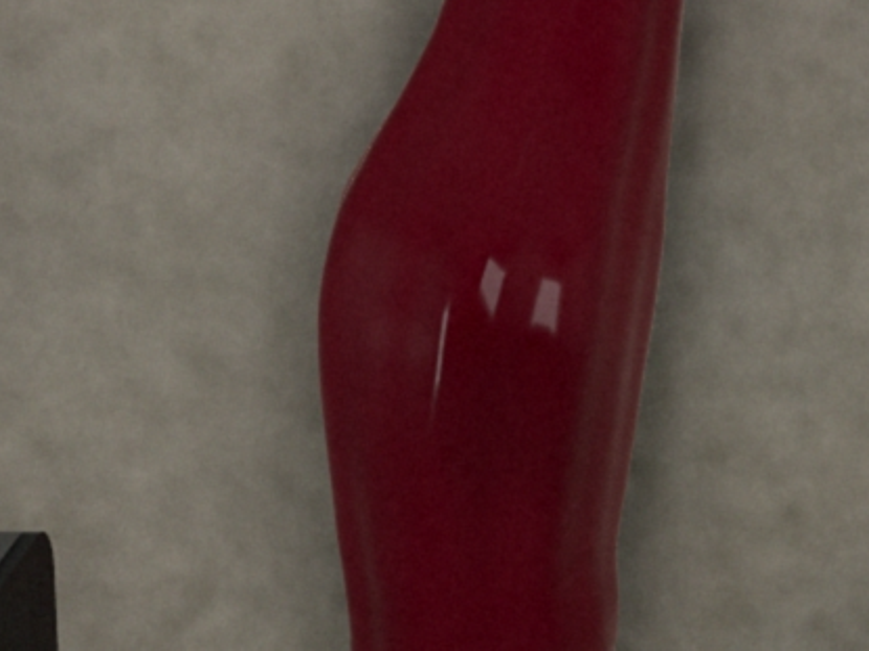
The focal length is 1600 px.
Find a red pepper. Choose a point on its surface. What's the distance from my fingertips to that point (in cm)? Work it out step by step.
Where the fingertips would meet: pixel (467, 619), depth: about 15.2 cm
Red pepper: pixel (470, 333), depth: about 18.4 cm
Ahead = object depth - fingertip depth = 18.4 - 15.2 = 3.2 cm
Right of the fingertips: about 0.0 cm
Down from the fingertips: about -2.6 cm
Total distance = sqrt(ahead^2 + right^2 + down^2) = sqrt(3.2^2 + 0.0^2 + (-2.6)^2) = 4.1 cm
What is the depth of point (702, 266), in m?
0.222
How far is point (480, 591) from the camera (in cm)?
19.8
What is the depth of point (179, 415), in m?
0.234
